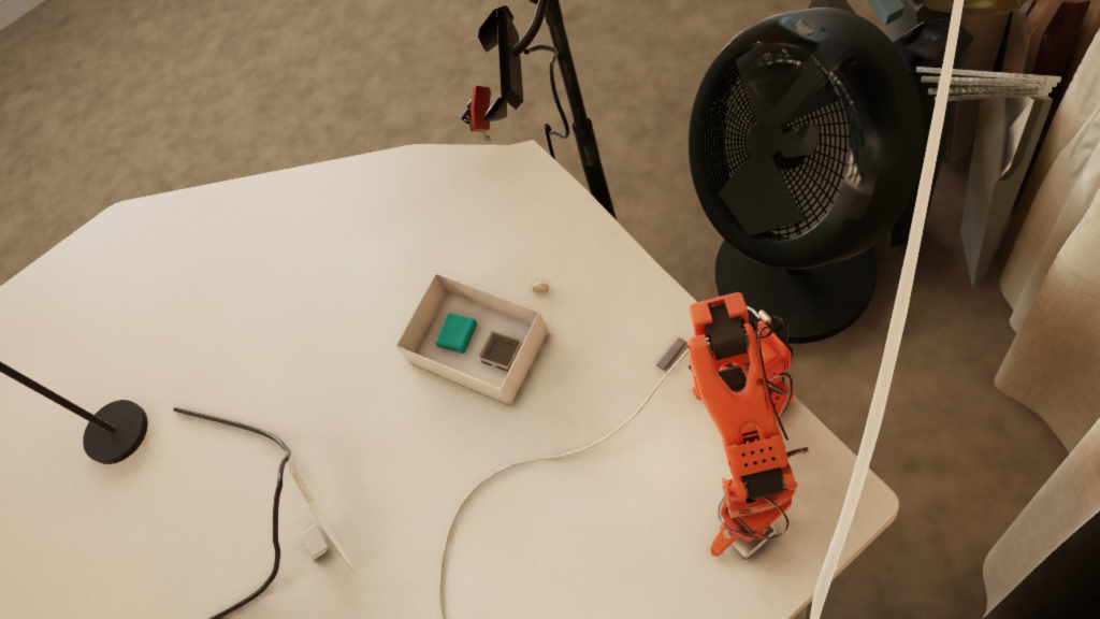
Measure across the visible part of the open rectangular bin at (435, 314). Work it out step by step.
Real size ≈ 16.9 cm
Edges: (414, 312), (532, 362)
Size in pixels = √((532 - 414)² + (362 - 312)²) = 128 px
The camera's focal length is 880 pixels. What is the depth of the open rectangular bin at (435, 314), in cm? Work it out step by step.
Distance = focal length × real size / size in pixels = 880 × 16.9 / 128 = 116.2 cm
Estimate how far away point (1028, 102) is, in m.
1.40
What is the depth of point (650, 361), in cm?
108.0
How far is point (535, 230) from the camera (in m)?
1.21
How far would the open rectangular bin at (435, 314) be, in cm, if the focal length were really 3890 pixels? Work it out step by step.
Distance = focal length × real size / size in pixels = 3890 × 16.9 / 128 = 513.6 cm
